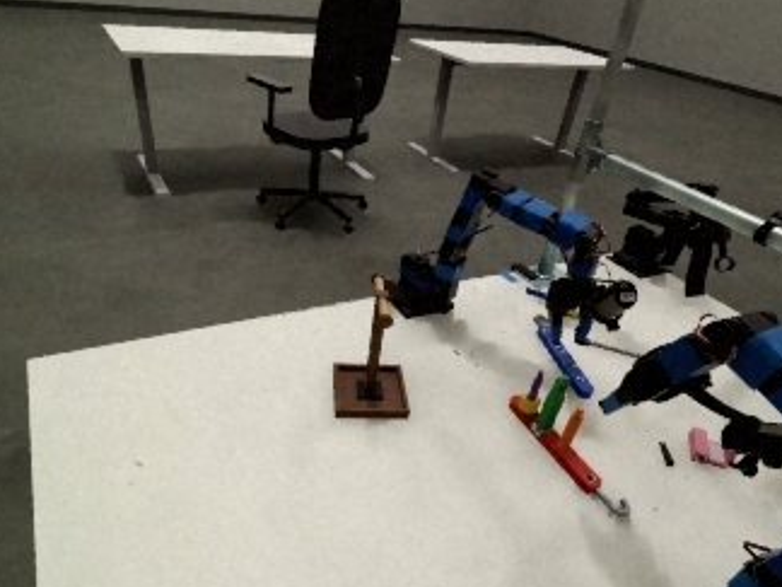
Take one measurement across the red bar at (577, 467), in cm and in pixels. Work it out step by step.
Actual size: about 20.9 cm
Edges: (509, 399), (625, 516)
Size in pixels = sqrt((625 - 509)^2 + (516 - 399)^2) = 165 px
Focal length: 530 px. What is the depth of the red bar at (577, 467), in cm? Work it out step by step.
Depth = focal length * actual size / size in pixels = 530 * 20.9 / 165 = 67.1 cm
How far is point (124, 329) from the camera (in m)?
2.017
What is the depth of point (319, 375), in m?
0.771
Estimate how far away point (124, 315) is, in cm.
208.9
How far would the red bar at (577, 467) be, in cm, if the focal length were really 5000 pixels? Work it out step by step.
Depth = focal length * actual size / size in pixels = 5000 * 20.9 / 165 = 633.3 cm
